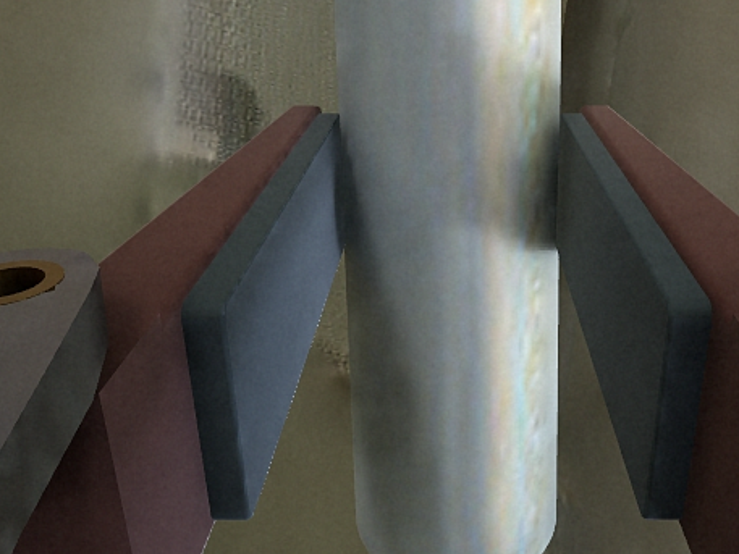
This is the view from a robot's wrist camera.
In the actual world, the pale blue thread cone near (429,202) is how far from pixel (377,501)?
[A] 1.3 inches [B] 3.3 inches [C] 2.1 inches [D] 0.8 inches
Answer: C
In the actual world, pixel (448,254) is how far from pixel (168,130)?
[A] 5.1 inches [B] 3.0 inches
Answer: A
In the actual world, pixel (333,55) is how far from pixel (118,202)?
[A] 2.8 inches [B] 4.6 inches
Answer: A
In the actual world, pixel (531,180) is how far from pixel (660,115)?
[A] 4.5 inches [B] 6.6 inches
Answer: B
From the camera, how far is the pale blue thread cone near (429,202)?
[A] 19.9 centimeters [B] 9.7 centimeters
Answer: B
